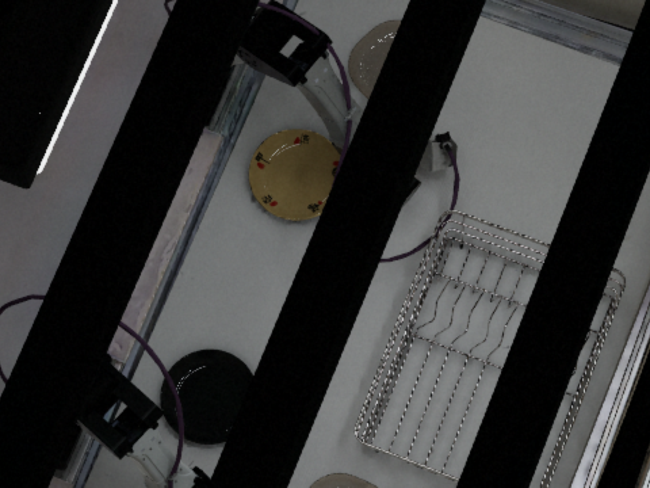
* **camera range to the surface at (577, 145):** 4.26 m
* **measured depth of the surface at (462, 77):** 4.30 m
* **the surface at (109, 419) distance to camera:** 4.17 m
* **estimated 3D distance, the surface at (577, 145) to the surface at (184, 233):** 0.65 m
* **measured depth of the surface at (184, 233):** 4.25 m
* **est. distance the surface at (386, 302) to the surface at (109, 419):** 0.48 m
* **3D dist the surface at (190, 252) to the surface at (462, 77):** 0.53 m
